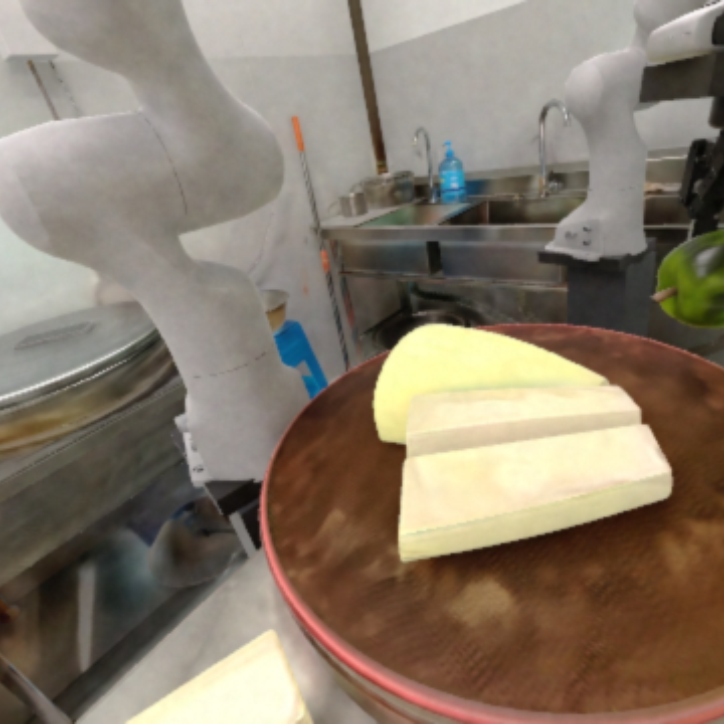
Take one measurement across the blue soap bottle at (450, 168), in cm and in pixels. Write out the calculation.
Real span ≈ 26.9 cm
Opposite edges: (449, 141), (453, 202)
Span in the image = sqrt((453 - 449)^2 + (202 - 141)^2) = 61 px
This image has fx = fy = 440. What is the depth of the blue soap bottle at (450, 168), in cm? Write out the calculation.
Depth = focal length * real span / span in the image = 440 * 26.9 / 61 = 194.0 cm
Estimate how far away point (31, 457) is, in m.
0.896
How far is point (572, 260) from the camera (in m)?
1.031
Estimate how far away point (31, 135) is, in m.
0.341
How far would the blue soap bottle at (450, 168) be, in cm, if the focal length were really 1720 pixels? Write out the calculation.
Depth = focal length * real span / span in the image = 1720 * 26.9 / 61 = 758.5 cm
